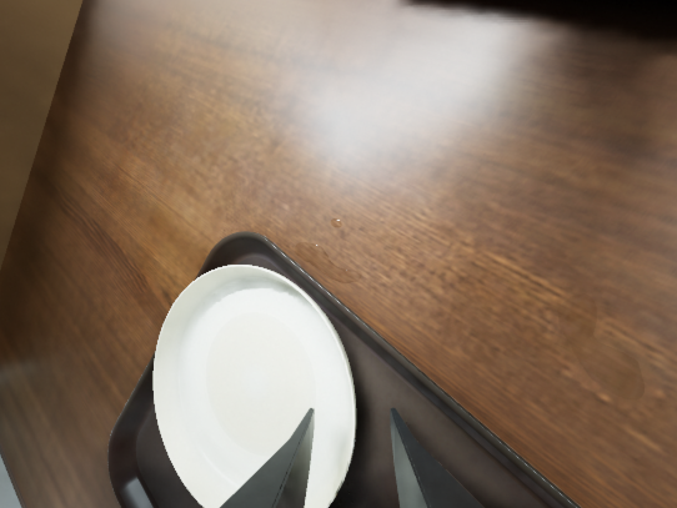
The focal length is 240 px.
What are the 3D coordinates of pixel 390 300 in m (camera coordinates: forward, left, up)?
(0.154, -0.037, -0.033)

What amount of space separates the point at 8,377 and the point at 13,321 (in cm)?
8.7

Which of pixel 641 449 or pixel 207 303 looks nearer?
pixel 641 449

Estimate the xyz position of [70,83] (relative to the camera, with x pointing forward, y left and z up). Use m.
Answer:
(0.383, 0.369, 0.233)

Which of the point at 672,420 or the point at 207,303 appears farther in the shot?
the point at 207,303

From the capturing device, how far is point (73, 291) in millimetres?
333

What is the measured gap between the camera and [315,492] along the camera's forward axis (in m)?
0.148

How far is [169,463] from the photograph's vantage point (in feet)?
0.732

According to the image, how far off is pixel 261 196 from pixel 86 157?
30.1 cm

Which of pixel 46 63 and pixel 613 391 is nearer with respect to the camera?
pixel 613 391

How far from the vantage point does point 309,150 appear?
0.196m

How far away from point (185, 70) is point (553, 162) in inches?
13.32

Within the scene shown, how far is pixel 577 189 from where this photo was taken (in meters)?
0.119

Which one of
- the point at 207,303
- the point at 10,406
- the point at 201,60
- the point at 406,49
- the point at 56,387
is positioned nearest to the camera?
the point at 406,49

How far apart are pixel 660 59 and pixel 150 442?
462 millimetres

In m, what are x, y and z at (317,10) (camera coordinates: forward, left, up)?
(0.206, 0.013, 0.190)

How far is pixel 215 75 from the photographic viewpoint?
0.252m

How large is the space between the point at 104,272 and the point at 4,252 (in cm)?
29.7

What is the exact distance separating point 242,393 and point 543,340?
8.34 inches

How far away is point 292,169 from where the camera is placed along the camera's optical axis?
20.0 cm

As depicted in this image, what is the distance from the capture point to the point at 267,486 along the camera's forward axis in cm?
8.1

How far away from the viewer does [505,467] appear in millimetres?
113

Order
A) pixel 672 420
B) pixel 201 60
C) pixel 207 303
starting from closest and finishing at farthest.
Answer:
1. pixel 672 420
2. pixel 207 303
3. pixel 201 60
